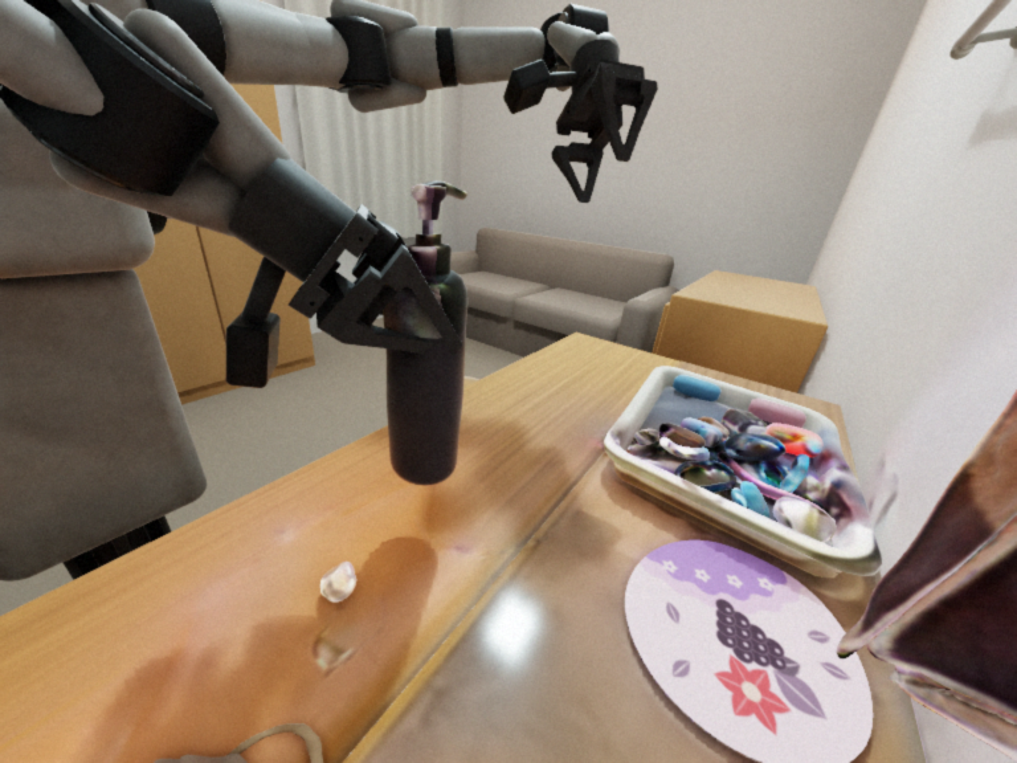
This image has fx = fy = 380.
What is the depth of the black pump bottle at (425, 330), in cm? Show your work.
Real span ≈ 22.5 cm
Endpoints: (425, 182), (425, 486)
Span in the image = 486 - 182 = 304 px
Distance = focal length * real span / span in the image = 380 * 22.5 / 304 = 28.1 cm
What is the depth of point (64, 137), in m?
0.151
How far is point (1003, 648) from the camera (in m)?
0.128
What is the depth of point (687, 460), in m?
0.461
